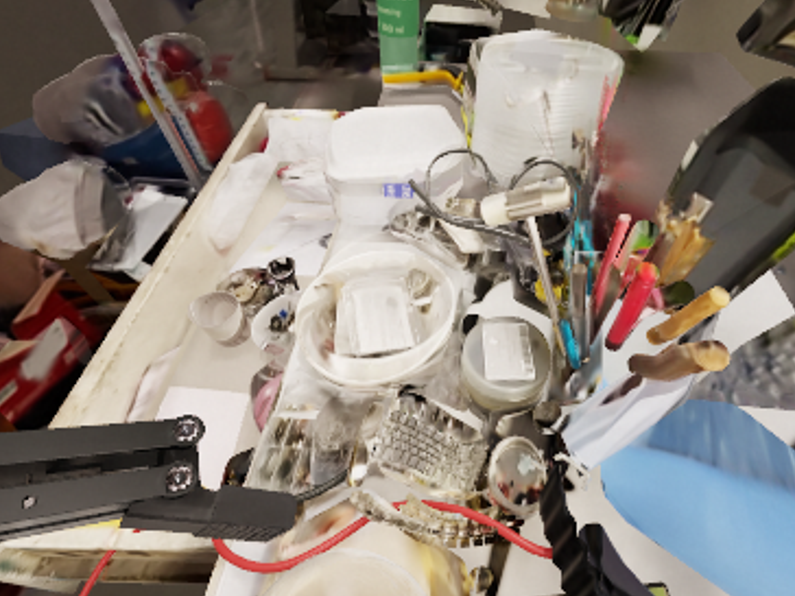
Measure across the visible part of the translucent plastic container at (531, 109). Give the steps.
True span ≈ 13.2 cm
Endpoints: (463, 96), (602, 124)
Span in pixels = √((602 − 463)² + (124 − 96)²) = 142 px
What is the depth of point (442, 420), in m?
0.262
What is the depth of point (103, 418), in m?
0.409
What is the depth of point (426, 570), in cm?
21.1
